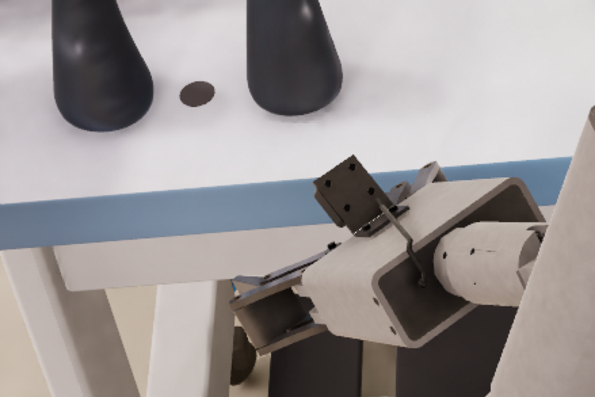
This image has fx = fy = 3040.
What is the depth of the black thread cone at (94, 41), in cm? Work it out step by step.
Physical size ≈ 4.9 cm
Edges: (51, 44), (134, 40)
Apparent size = √((134 − 51)² + (44 − 40)²) = 83 px
Depth = focal length × physical size / apparent size = 3040 × 4.9 / 83 = 179.5 cm
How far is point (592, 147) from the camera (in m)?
1.02
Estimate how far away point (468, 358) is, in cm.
259.3
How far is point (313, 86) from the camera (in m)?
1.80
